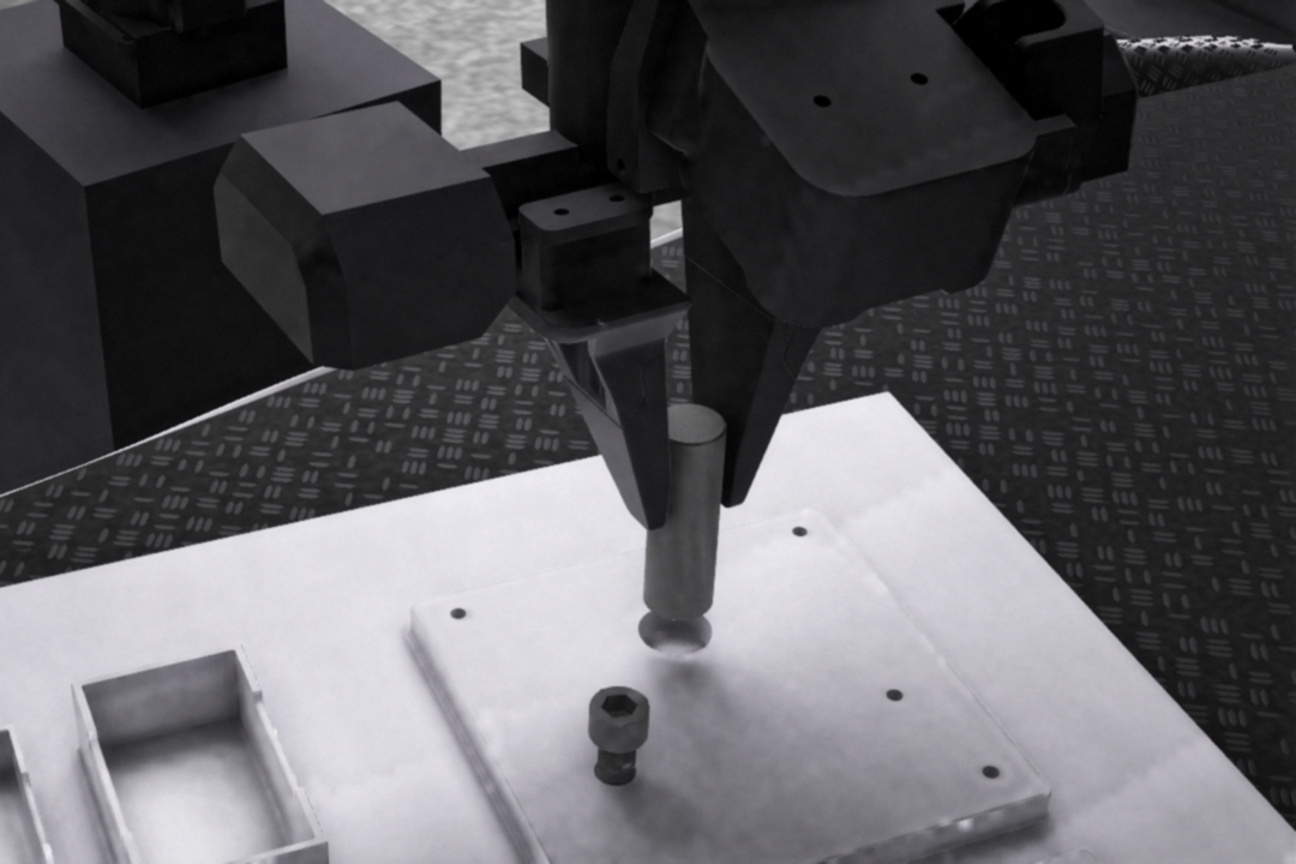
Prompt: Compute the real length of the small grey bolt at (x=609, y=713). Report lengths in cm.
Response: 2.2

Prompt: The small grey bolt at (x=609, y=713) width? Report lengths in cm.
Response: 1.2

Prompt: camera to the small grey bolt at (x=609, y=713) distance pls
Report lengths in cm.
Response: 46.8

